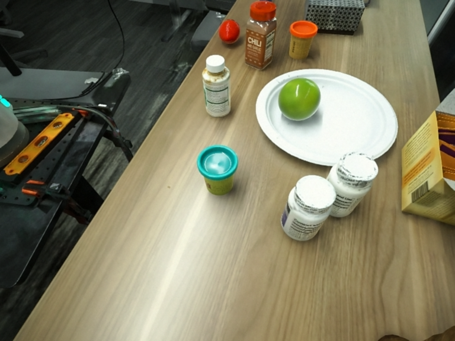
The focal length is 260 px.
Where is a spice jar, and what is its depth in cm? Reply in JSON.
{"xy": [262, 55], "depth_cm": 48.8}
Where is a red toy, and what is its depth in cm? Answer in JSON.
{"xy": [230, 31], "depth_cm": 53.7}
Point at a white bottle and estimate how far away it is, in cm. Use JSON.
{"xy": [221, 86], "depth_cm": 39.1}
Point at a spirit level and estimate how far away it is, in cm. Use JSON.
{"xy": [8, 173], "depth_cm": 54.3}
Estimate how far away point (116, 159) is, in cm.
174.8
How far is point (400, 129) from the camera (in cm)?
42.1
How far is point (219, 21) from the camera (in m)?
1.742
